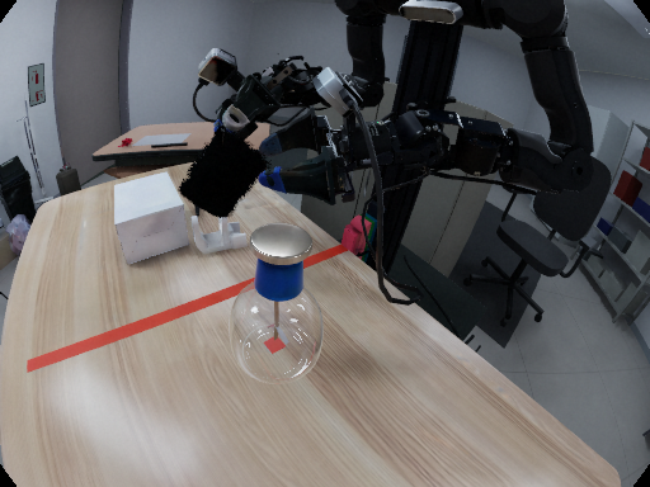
What's the range from the camera to the white holder stand near <215, 244>? A rough figure will do.
=> About 41 centimetres.
Looking at this photo, what's the depth of the white box near <156, 225>? A rough figure will do.
=> About 36 centimetres.
Of the black fur cloth near <215, 192> and the blue stopper near <274, 268>, which one is farther from the camera?
=> The black fur cloth.
